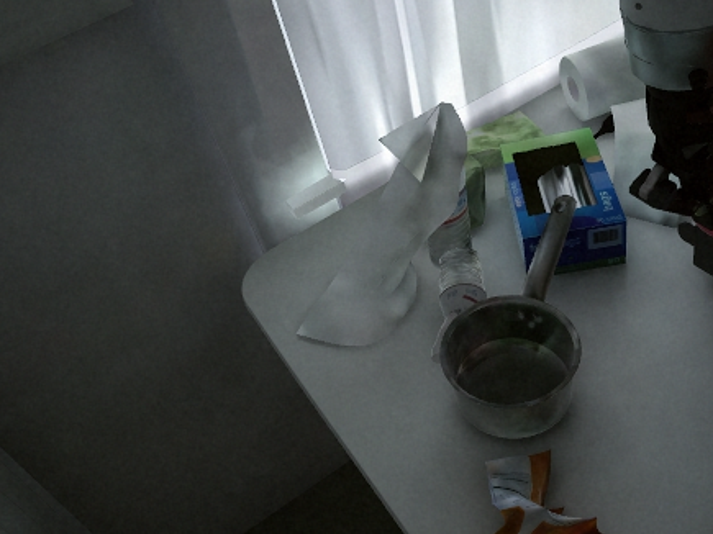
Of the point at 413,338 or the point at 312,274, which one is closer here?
the point at 413,338

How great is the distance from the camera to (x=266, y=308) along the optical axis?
103.9cm

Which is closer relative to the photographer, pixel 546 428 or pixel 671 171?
pixel 671 171

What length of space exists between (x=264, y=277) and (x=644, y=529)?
0.617 meters

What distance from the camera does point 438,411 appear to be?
2.783ft

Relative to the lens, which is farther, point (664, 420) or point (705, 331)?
point (705, 331)

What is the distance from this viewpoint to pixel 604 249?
3.033 ft

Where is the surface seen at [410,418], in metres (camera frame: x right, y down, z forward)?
(0.064, 0.178, 0.851)

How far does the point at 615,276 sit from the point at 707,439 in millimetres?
250

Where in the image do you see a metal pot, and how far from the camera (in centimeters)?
(525, 372), 85.6 centimeters

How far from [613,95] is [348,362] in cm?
59.1

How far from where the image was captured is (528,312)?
33.01 inches

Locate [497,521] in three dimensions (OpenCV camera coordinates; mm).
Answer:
(144, 260, 739)

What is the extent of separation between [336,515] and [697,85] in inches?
53.40

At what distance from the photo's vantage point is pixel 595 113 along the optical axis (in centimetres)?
113.9

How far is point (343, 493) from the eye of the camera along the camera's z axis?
163.9 centimetres

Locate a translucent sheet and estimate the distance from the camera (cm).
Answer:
[395, 239], 93.5 cm

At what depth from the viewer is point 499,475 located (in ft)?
2.377

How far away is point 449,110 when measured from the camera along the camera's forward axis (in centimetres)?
83.9

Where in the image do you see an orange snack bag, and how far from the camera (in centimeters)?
(548,533), 66.7 centimeters
